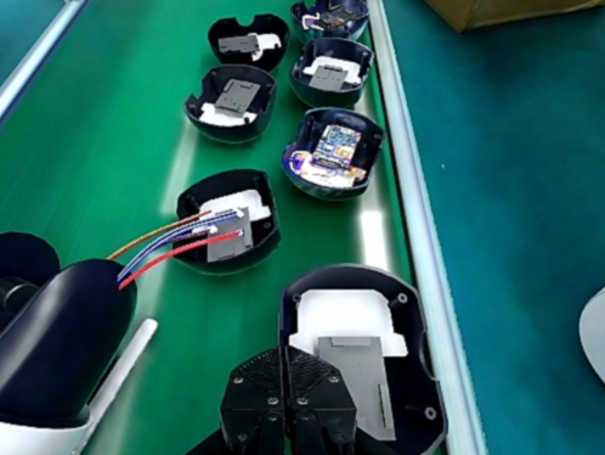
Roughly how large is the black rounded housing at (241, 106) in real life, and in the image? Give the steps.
Physical span ≈ 9.3 cm
Edges: (201, 86), (269, 120)
Span in pixels = √((269 − 201)² + (120 − 86)²) = 76 px
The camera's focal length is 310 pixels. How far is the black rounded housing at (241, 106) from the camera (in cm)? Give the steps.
Distance from the camera = focal length × physical span / span in pixels = 310 × 9.3 / 76 = 37.9 cm
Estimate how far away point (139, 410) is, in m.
0.238
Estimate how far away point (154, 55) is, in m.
0.475
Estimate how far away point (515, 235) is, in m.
0.299
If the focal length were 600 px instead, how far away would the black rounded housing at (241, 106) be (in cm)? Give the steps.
Distance from the camera = focal length × physical span / span in pixels = 600 × 9.3 / 76 = 73.4 cm
